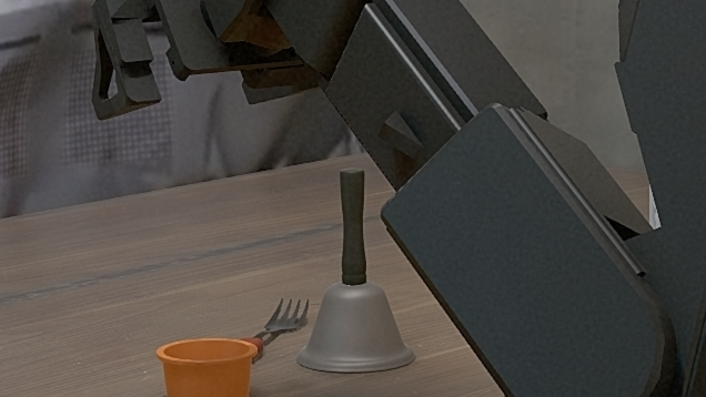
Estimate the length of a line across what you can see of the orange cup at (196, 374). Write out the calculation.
True span: about 5.2 cm
Edge pixels: (164, 374), (250, 374)
Apparent span = 250 - 164 = 86 px
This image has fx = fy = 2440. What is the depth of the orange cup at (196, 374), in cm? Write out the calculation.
Distance = focal length * true span / apparent span = 2440 * 5.2 / 86 = 147.5 cm
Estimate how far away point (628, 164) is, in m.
2.32
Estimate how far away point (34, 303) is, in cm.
177.1
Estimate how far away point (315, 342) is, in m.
1.57
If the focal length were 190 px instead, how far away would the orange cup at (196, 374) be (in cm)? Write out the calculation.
Distance = focal length * true span / apparent span = 190 * 5.2 / 86 = 11.5 cm
